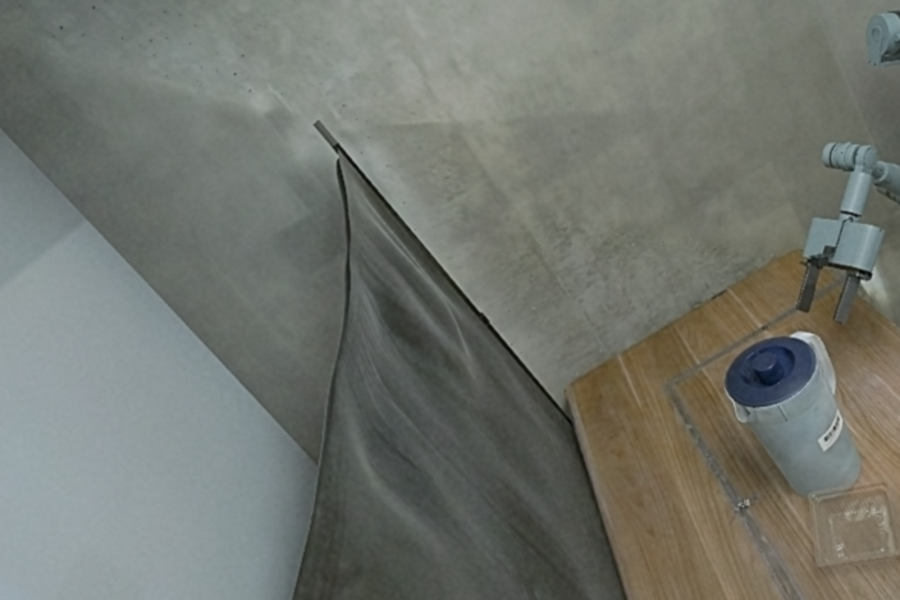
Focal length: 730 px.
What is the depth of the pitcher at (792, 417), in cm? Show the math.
Real size ~ 14.8 cm
Opposite edges: (752, 431), (837, 403)
Size in pixels = sqrt((837 - 752)**2 + (431 - 403)**2) = 89 px
Depth = focal length * real size / size in pixels = 730 * 14.8 / 89 = 121.4 cm
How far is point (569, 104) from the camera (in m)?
1.730
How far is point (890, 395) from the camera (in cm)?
140.2
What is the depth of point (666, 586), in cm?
131.9
